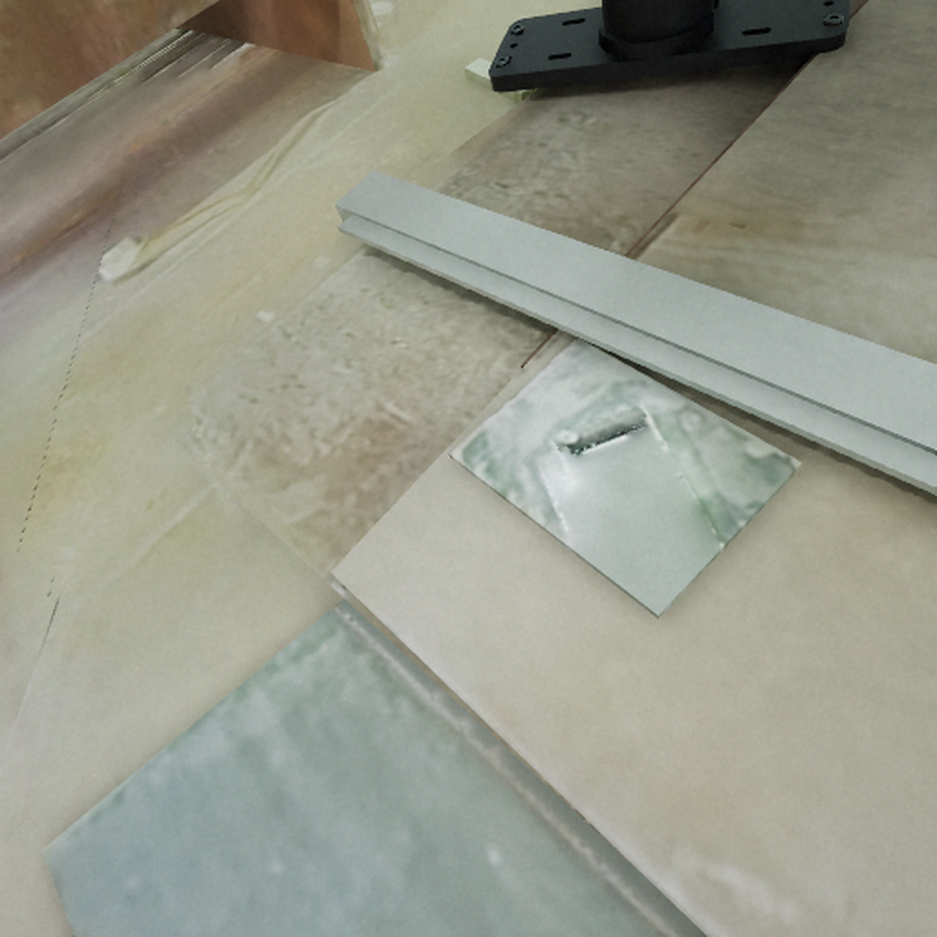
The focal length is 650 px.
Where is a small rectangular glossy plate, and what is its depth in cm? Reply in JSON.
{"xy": [654, 507], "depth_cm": 22.4}
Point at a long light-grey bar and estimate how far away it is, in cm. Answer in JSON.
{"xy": [403, 220], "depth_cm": 32.6}
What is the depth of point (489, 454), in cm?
25.3
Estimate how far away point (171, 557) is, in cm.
33.7
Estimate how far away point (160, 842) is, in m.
0.252
